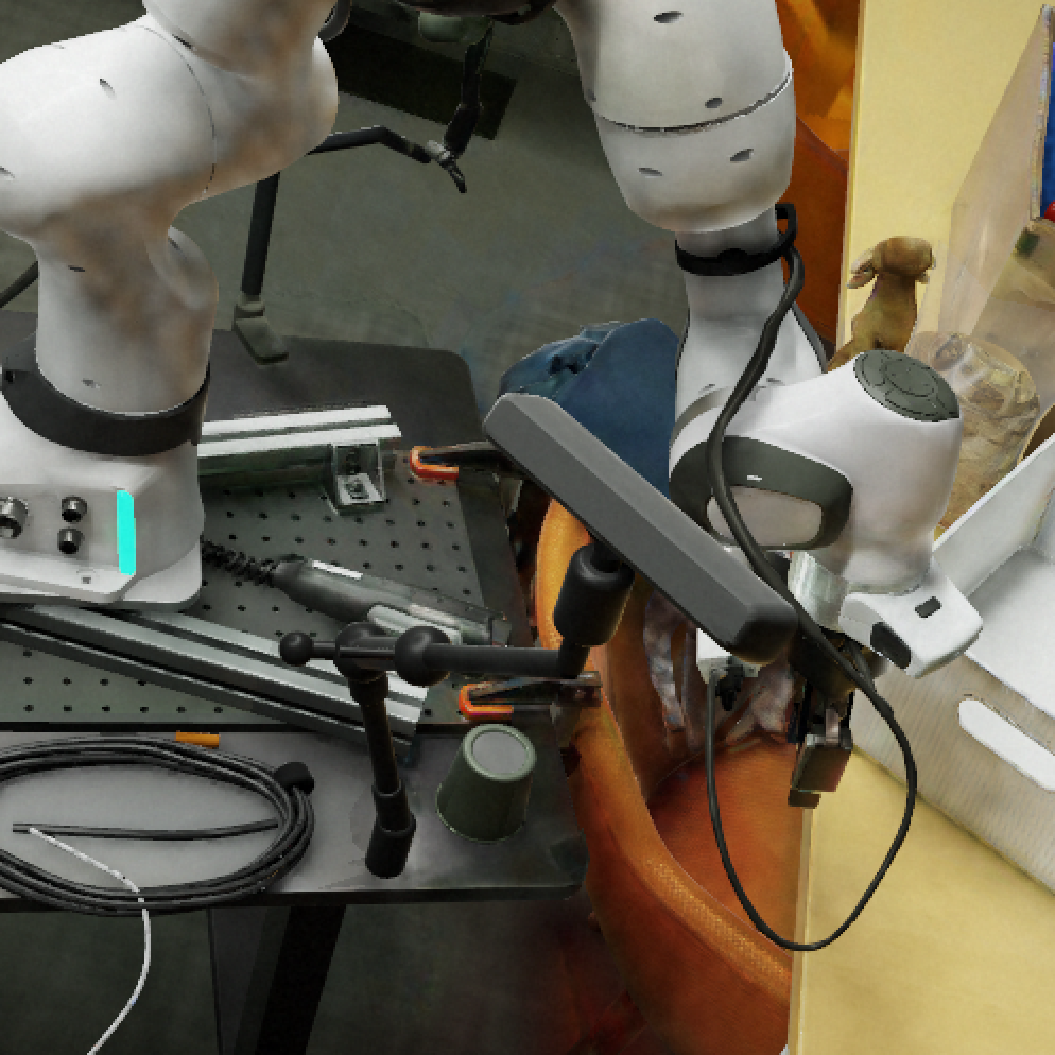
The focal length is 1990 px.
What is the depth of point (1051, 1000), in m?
1.49
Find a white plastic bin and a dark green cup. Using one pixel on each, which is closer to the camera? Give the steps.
White plastic bin: pixel (1007, 737), depth: about 166.9 cm
Dark green cup: pixel (502, 790), depth: about 138.8 cm
Comparison: 138.8 < 166.9
Closer to the camera: dark green cup
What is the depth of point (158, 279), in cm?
122.7
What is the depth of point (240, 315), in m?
1.73
